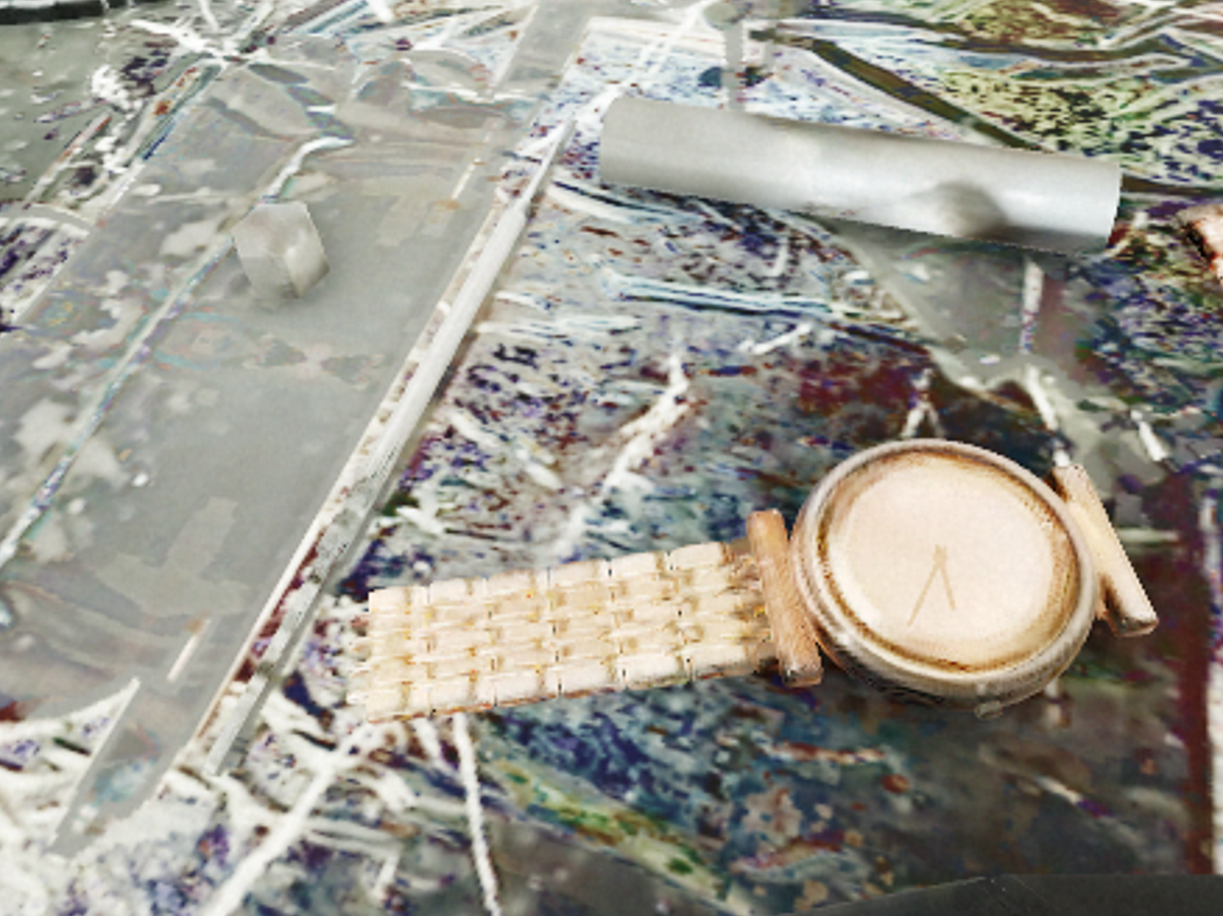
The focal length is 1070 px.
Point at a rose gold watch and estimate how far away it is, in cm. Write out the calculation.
Location: (920, 554)
Edges: (430, 584), (1136, 577)
Span in the image = √((1136 − 430)² + (584 − 577)²) = 706 px
Real span ≈ 10.2 cm
Distance from the camera = focal length × real span ÷ span in the image = 1070 × 10.2 ÷ 706 = 15.5 cm
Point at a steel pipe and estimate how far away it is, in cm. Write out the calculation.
Location: (1028, 219)
Edges: (600, 132), (1115, 212)
Span in the image = √((1115 − 600)² + (212 − 132)²) = 521 px
Real span ≈ 9.3 cm
Distance from the camera = focal length × real span ÷ span in the image = 1070 × 9.3 ÷ 521 = 19.1 cm
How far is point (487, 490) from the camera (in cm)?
17.6
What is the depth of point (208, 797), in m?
0.149
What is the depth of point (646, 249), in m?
0.208
